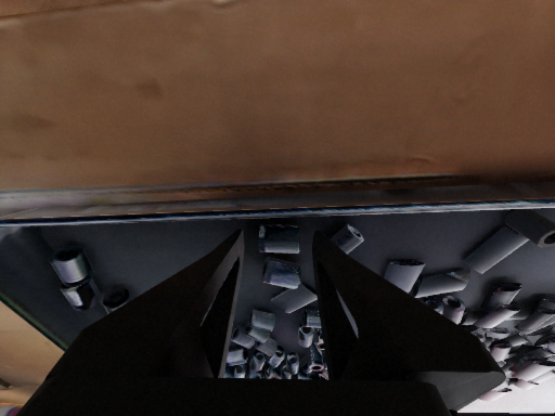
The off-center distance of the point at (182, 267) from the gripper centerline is 6.7 cm to the left.
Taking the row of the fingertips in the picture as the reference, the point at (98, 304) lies below it.
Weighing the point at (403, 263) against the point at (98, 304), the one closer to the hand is the point at (403, 263).
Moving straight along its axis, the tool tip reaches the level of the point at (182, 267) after 1.0 cm.
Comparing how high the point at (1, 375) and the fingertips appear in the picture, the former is lower.
